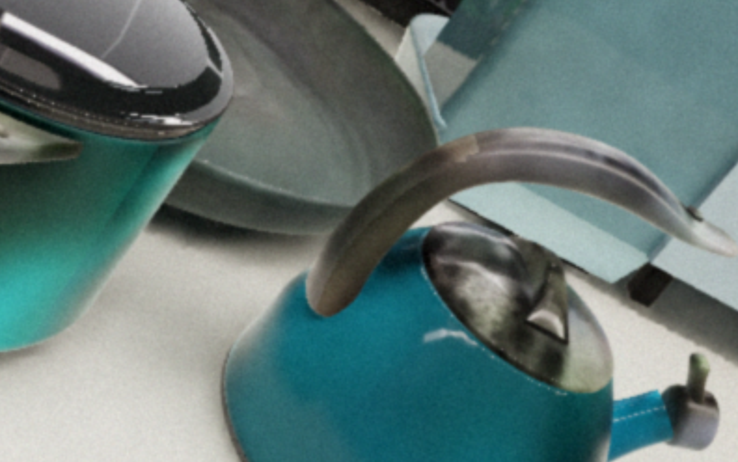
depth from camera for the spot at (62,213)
about 29.6 cm
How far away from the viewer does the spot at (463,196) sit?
about 58.4 cm
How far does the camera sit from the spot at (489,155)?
about 33.1 cm
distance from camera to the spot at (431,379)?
about 33.3 cm
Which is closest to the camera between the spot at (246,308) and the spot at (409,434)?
the spot at (409,434)
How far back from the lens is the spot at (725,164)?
about 57.7 cm
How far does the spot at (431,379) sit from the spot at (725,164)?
about 29.5 cm
